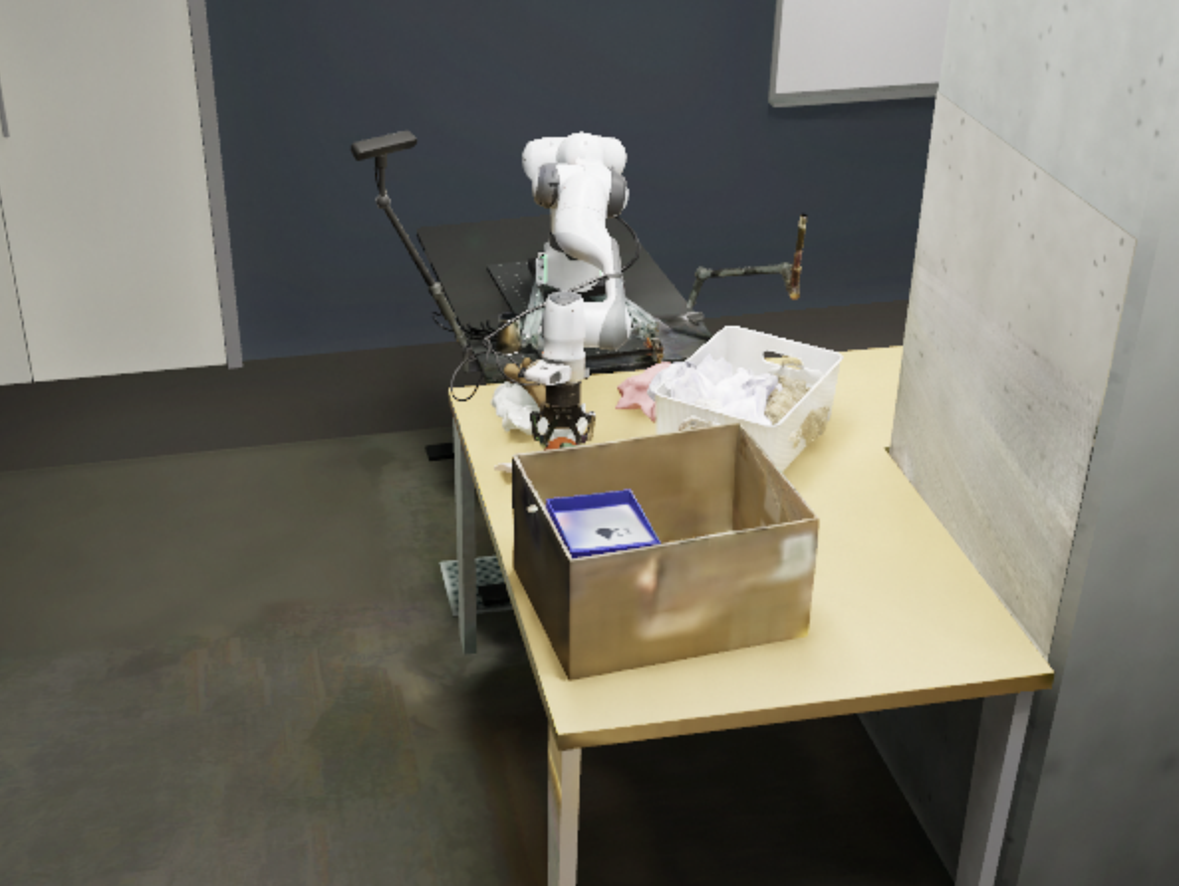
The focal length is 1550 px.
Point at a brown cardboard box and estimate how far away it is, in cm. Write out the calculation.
Position in the image: (751, 583)
Opposite edges: (514, 571), (819, 527)
Size in the image = sqrt((819 - 514)^2 + (571 - 527)^2) = 308 px
Physical size: about 59.9 cm
Depth = focal length * physical size / size in the image = 1550 * 59.9 / 308 = 301.4 cm
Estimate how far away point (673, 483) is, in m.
3.056
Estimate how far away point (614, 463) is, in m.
2.992
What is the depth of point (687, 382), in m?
3.391
